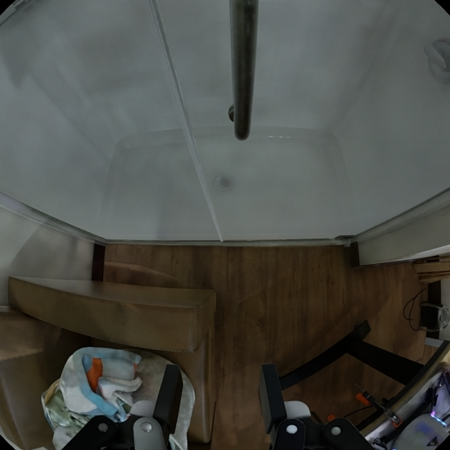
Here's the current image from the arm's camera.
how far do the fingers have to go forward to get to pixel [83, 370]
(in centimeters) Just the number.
12.6

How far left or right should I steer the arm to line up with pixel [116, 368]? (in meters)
0.242 left

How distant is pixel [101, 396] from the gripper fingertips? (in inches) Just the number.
15.9

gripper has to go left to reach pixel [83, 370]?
Yes

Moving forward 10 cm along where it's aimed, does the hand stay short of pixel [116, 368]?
Yes

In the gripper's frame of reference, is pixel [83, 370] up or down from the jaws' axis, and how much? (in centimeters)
21.8 down

